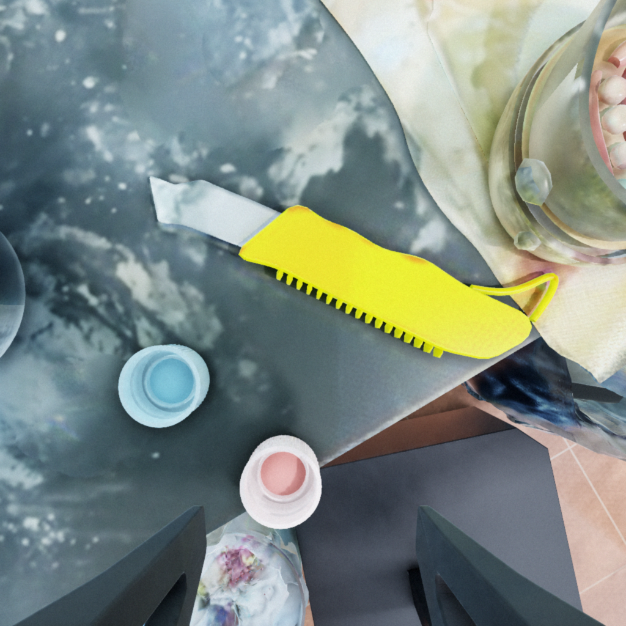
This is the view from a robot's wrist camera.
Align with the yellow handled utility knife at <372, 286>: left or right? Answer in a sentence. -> To bring the tool in line with the yellow handled utility knife at <372, 286>, nudge it right.
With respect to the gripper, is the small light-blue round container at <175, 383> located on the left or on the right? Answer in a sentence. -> To grasp the small light-blue round container at <175, 383>, the jaws have to slide left.
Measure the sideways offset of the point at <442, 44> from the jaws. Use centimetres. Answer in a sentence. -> To be in line with the point at <442, 44>, the fingertips should slide 5.8 centimetres right.
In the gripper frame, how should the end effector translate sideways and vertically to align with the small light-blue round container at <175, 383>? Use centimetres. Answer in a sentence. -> To line the gripper up with the small light-blue round container at <175, 383> in its own frame, it should move 5.7 centimetres left and 1.6 centimetres up.
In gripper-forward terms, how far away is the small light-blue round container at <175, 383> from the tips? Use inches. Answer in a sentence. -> The fingertips would draw even with the small light-blue round container at <175, 383> after a forward move of 2.3 inches.
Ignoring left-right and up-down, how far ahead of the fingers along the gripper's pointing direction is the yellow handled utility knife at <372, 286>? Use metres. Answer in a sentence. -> The approach-axis offset between the TCP and the yellow handled utility knife at <372, 286> is 0.060 metres.
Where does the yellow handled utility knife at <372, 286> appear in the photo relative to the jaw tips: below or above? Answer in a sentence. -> In the photo, the yellow handled utility knife at <372, 286> is above the jaw tips.
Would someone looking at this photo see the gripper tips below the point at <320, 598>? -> No.
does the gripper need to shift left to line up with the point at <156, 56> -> yes
